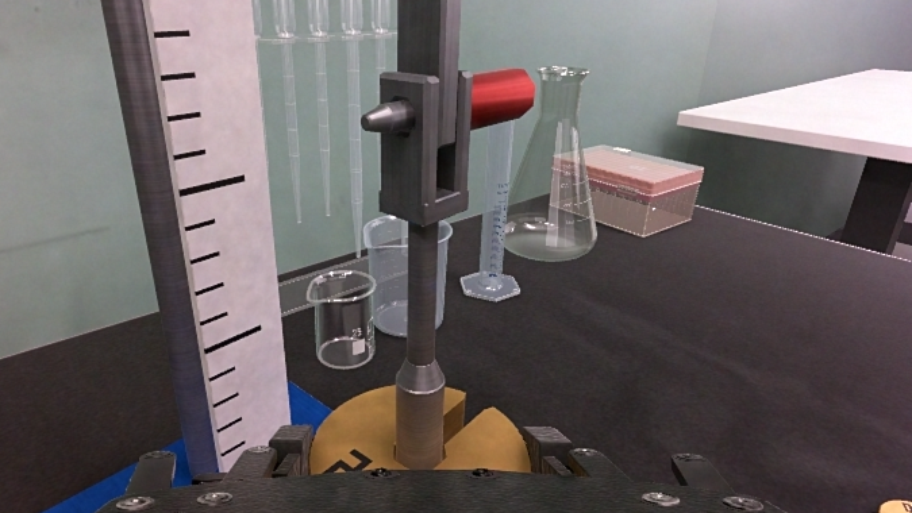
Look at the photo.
fingertip proximity the pipette tip box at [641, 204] or the clear graduated cylinder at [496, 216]	the clear graduated cylinder
the clear conical flask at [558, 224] in-plane end effector correction	right: 4.9 inches, up: 4.2 inches
end effector approach distance the clear conical flask	12.1 inches
